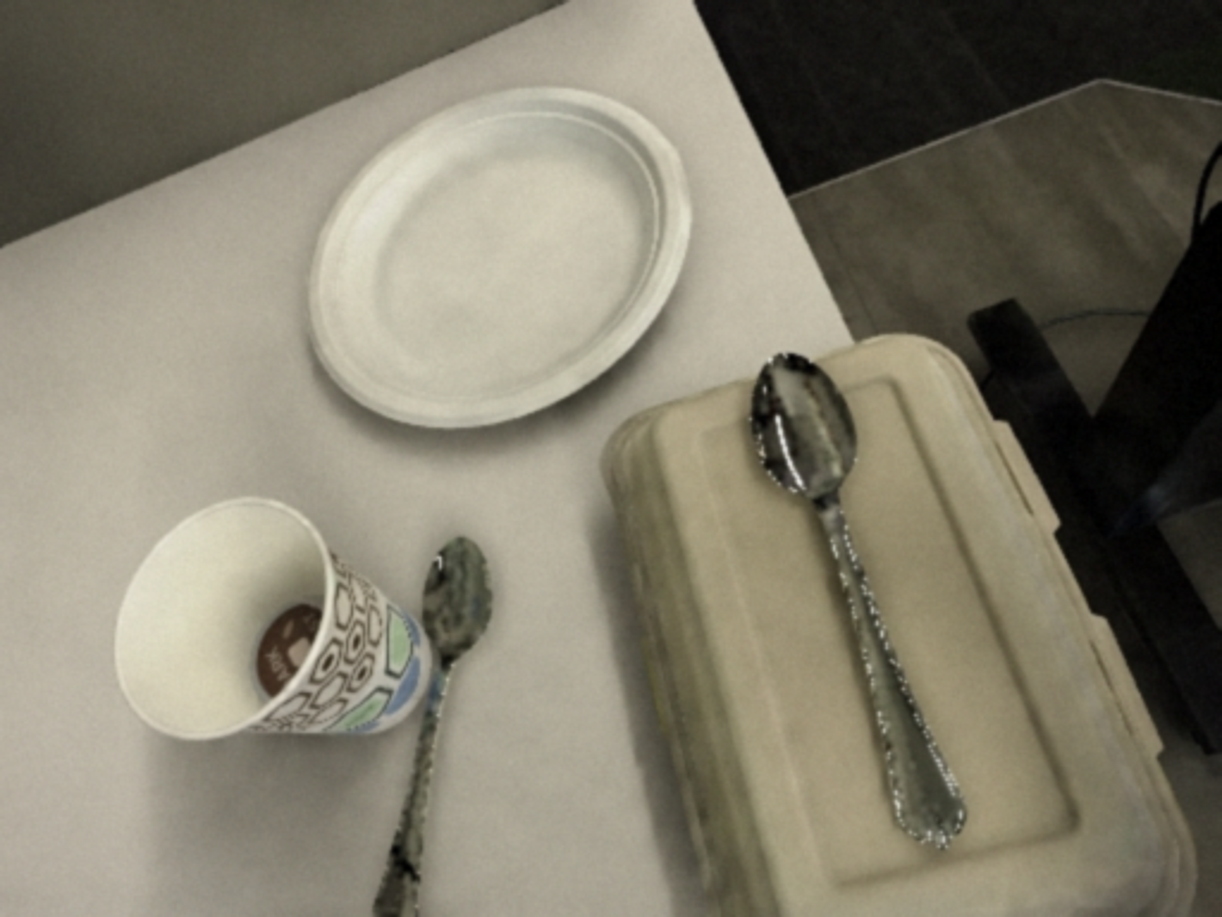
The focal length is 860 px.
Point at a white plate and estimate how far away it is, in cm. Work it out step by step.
Pixel: (433, 239)
Edge pixels: (355, 398), (639, 115)
Size in the image = sqrt((639 - 355)^2 + (398 - 115)^2) = 401 px
True size: about 22.3 cm
Depth = focal length * true size / size in the image = 860 * 22.3 / 401 = 47.8 cm
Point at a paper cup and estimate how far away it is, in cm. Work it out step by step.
Pixel: (177, 665)
Edge pixels: (265, 499), (275, 733)
Size in the image = sqrt((275 - 265)^2 + (733 - 499)^2) = 234 px
True size: about 8.7 cm
Depth = focal length * true size / size in the image = 860 * 8.7 / 234 = 32.0 cm
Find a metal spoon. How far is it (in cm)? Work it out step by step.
Pixel: (815, 450)
Edge pixels: (775, 356), (956, 833)
Size in the image = sqrt((956 - 775)^2 + (833 - 356)^2) = 510 px
True size: about 17.0 cm
Depth = focal length * true size / size in the image = 860 * 17.0 / 510 = 28.7 cm
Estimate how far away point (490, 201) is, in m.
0.51
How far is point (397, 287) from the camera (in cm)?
50.3
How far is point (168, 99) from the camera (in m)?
0.55
